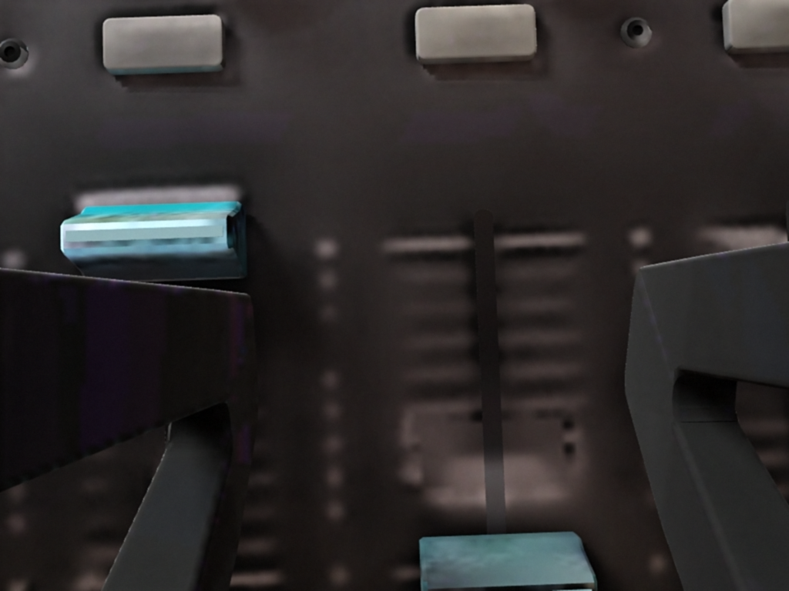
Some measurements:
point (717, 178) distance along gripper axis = 31 mm
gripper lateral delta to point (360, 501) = 10 mm to the left
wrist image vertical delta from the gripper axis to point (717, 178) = 11 mm up
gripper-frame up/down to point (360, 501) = 29 mm down
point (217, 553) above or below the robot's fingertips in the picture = below
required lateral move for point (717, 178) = right
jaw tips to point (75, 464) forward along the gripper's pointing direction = 15 mm
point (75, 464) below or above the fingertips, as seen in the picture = below
